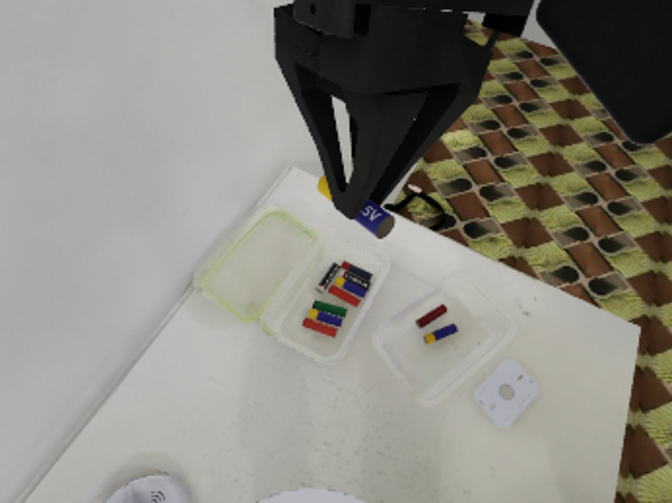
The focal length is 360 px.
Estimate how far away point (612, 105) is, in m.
0.078
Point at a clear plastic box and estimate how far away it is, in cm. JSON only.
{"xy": [418, 373], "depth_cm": 48.3}
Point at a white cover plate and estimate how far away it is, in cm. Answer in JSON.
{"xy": [502, 412], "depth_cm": 46.6}
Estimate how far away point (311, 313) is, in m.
0.498
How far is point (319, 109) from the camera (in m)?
0.158
